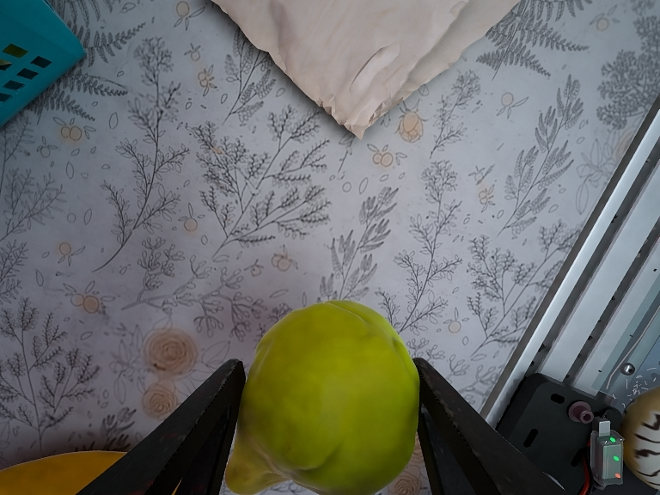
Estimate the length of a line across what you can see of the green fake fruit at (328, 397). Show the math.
True size ≈ 5.3 cm
Opposite edges: (241, 397), (419, 397)
Apparent size = 419 − 241 = 178 px
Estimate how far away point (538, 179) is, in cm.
16.8
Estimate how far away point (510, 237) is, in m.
0.17
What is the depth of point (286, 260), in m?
0.17
